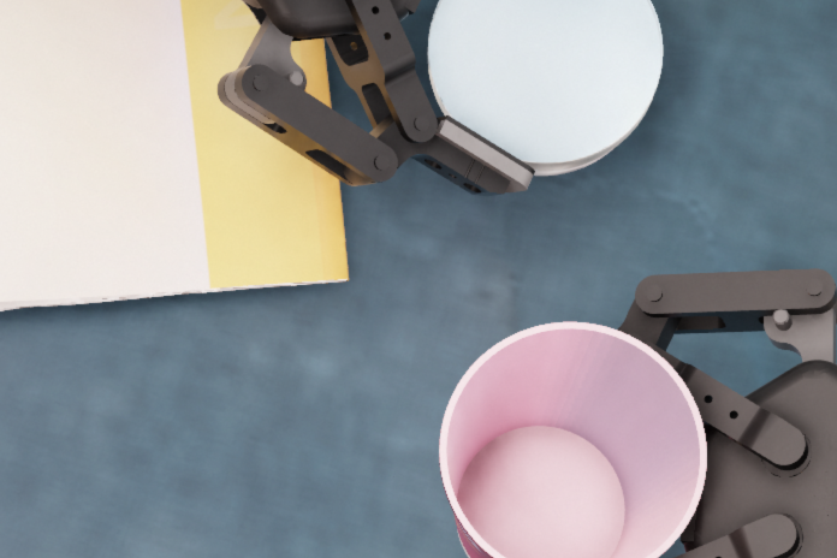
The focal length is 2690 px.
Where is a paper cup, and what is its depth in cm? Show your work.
Position in the image: (592, 482)
Opposite edges: (439, 455), (706, 455)
Size in the image = 706 - 439 = 267 px
True size ≈ 7.6 cm
Distance from the camera = focal length · true size / size in the image = 2690 · 7.6 / 267 = 76.6 cm
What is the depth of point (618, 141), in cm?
89.4
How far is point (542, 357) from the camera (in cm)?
79.0
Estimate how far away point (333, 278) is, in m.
0.952
